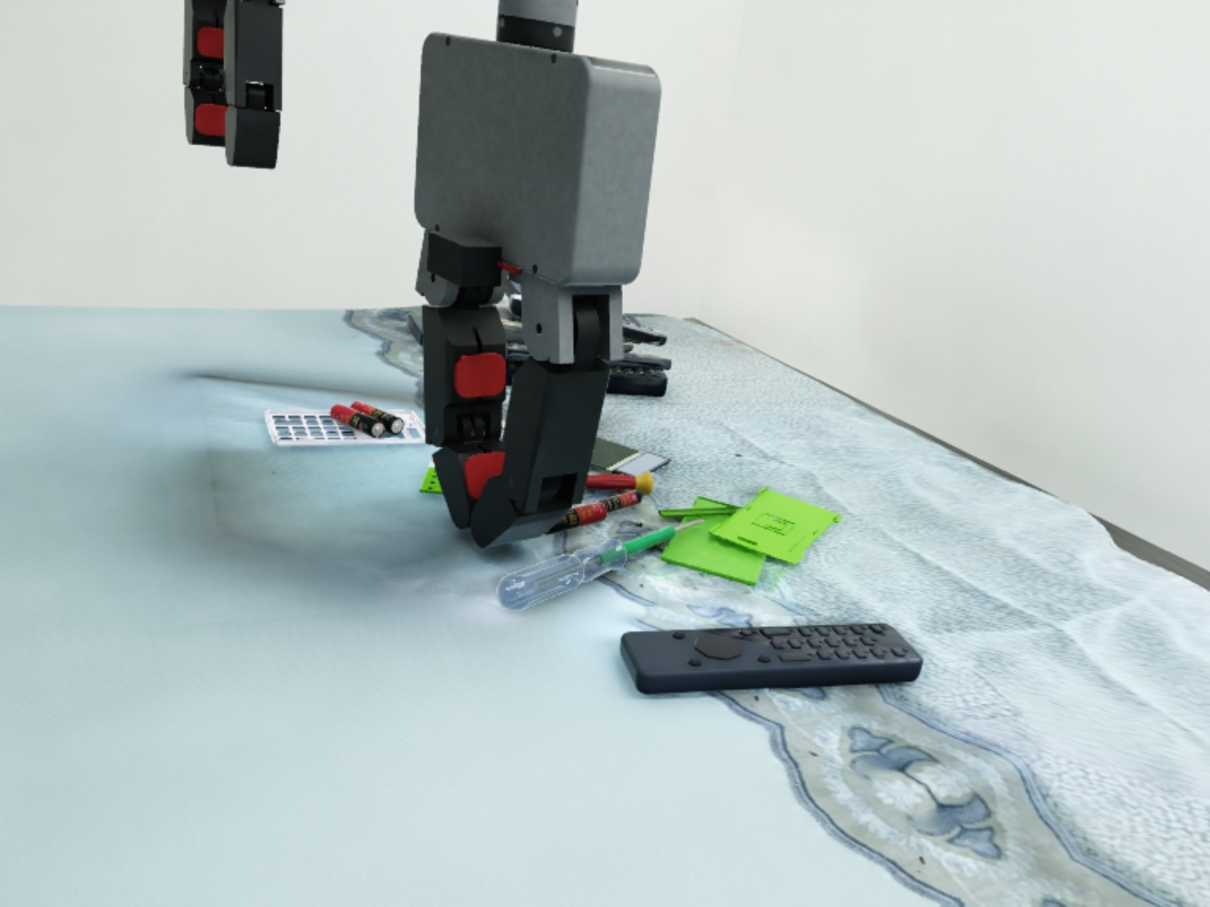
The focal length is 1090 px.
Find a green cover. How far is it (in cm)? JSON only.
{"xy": [791, 521], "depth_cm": 78.7}
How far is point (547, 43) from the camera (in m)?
0.575
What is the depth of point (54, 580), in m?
0.566
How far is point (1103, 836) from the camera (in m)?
0.498
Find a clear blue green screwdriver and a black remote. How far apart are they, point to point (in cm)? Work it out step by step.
Clear blue green screwdriver: at (579, 567), depth ≈ 63.8 cm
Black remote: at (832, 666), depth ≈ 58.0 cm
Gap in the image plane ≈ 15.1 cm
Depth gap = 63.8 - 58.0 = 5.8 cm
Straight-line distance = sqrt(gap in the image plane^2 + depth gap^2) = sqrt(15.1^2 + 5.8^2) = 16.2 cm
